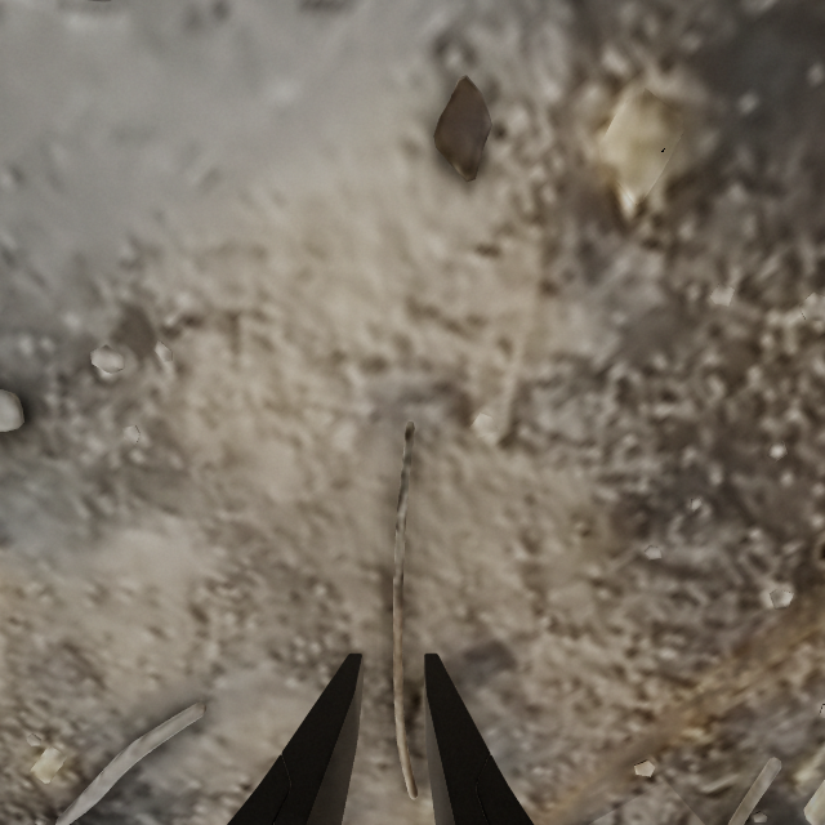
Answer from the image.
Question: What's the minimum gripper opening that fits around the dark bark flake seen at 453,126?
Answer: 1.3 cm.

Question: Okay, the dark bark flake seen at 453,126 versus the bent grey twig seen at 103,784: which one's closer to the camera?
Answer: The dark bark flake.

